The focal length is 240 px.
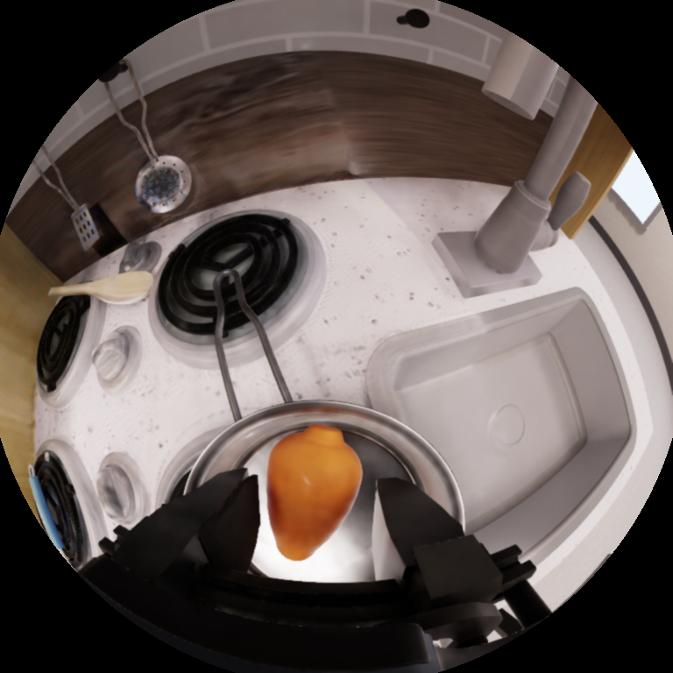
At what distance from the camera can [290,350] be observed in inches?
5.26

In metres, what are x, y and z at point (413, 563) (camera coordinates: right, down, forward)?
(0.014, 0.040, 0.028)

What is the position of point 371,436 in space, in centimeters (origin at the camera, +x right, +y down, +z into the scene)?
(1.5, 4.2, 9.5)

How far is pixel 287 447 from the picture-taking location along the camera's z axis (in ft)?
0.22

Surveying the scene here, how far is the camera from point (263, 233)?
0.492ft

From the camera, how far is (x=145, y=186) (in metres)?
0.13

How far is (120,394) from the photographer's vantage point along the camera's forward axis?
0.389ft

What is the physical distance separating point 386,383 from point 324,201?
16.4cm

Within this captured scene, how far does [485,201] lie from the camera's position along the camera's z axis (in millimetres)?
206

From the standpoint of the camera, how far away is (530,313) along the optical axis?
0.468ft

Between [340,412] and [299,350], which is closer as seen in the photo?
[340,412]

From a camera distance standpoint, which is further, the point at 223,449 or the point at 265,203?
the point at 265,203

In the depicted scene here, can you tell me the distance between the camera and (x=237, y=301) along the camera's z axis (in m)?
0.13

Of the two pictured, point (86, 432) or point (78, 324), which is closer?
point (86, 432)

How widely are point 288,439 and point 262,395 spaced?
57 millimetres

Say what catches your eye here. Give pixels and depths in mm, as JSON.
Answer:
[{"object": "silver hanging skimmer", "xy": [141, 193], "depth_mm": 131}, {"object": "hanging slotted turner", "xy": [95, 236], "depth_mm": 135}, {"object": "stove knob", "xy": [114, 350], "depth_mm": 114}, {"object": "wooden spatula", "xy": [115, 285], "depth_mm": 144}, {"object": "orange vegetable", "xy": [329, 468], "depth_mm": 61}]

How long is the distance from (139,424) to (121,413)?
0.02 metres

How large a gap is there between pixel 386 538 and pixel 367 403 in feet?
0.27
